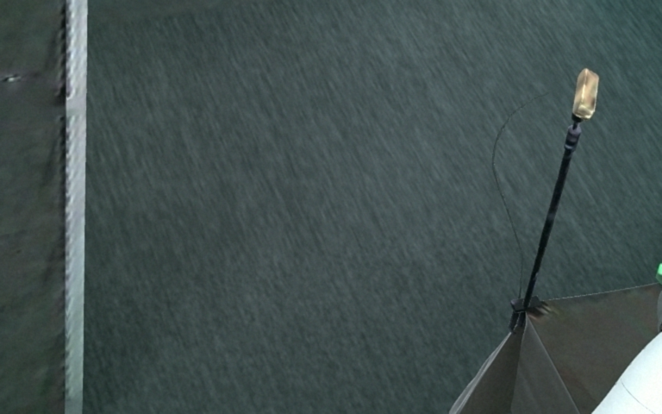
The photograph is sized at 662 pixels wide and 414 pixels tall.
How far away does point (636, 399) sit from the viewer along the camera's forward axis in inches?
91.66

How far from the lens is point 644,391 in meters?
2.321

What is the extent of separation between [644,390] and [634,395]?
1.6cm

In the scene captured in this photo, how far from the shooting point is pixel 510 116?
2.617 metres

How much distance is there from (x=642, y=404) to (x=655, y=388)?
29 mm

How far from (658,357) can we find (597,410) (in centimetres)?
12.1

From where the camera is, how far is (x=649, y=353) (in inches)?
91.94

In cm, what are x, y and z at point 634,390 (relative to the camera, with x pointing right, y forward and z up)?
(40.5, 233.0, -24.4)

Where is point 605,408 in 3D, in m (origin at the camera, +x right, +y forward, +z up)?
(0.371, 2.364, -0.272)

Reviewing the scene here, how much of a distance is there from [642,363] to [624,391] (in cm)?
4.5

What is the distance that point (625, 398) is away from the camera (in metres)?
2.338

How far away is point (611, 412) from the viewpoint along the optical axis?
7.711 feet

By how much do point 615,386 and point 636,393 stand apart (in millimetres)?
46

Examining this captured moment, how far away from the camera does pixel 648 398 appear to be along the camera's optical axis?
231.7cm

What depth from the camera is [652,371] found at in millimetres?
2319

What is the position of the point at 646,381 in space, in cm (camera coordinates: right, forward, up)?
(41.9, 232.1, -23.2)

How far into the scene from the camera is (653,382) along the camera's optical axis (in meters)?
2.315

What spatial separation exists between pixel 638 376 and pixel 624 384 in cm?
2.6
